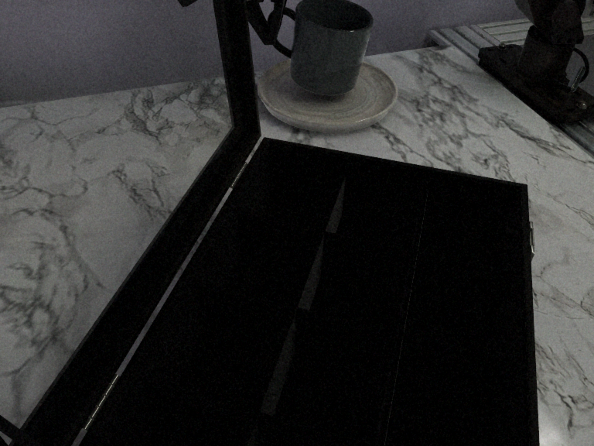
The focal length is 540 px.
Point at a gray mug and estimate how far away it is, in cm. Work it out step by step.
Position in the image: (329, 61)
Endpoints: (293, 36), (364, 56)
Apparent span = √((364 - 293)² + (56 - 36)²) = 74 px
True span ≈ 9.1 cm
Depth = focal length × true span / apparent span = 540 × 9.1 / 74 = 66.4 cm
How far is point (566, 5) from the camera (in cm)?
64.8
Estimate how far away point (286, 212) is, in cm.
54.9
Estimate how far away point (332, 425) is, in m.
0.383
